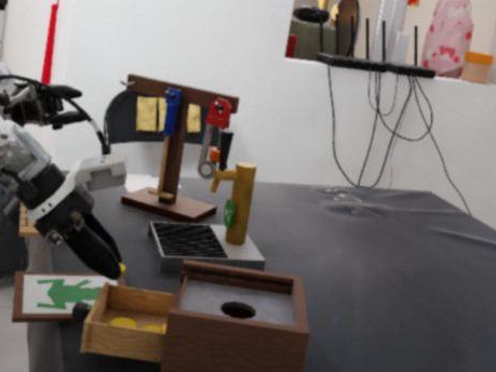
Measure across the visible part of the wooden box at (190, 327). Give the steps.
Real size ≈ 26.4 cm
Edges: (72, 310), (306, 345)
Size in the image = sqrt((306 - 72)^2 + (345 - 310)^2) = 237 px
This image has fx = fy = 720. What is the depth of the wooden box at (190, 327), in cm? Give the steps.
Depth = focal length * real size / size in the image = 720 * 26.4 / 237 = 80.2 cm
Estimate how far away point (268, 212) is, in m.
1.39
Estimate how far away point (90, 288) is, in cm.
94.2
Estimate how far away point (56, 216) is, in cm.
78.5
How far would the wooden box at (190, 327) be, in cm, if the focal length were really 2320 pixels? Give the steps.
Depth = focal length * real size / size in the image = 2320 * 26.4 / 237 = 258.4 cm
